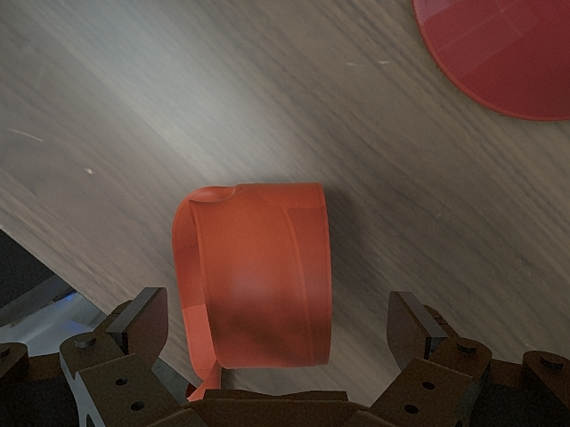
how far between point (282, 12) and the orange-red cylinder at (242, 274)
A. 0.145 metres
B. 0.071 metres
A
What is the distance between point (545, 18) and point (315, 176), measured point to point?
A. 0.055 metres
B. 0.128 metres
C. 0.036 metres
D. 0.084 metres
B
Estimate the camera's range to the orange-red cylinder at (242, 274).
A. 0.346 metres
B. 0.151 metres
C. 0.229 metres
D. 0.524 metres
B
